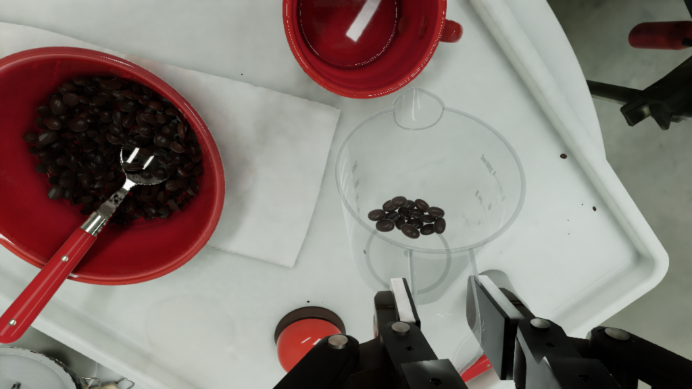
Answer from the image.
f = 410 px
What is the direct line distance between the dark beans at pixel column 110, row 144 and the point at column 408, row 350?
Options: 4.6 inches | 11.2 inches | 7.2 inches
11.2 inches
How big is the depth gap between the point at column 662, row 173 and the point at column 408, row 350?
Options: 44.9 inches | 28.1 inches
44.9 inches
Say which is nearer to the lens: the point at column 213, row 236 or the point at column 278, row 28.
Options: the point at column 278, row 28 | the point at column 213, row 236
the point at column 278, row 28
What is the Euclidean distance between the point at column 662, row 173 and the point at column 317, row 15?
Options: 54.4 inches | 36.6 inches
54.4 inches
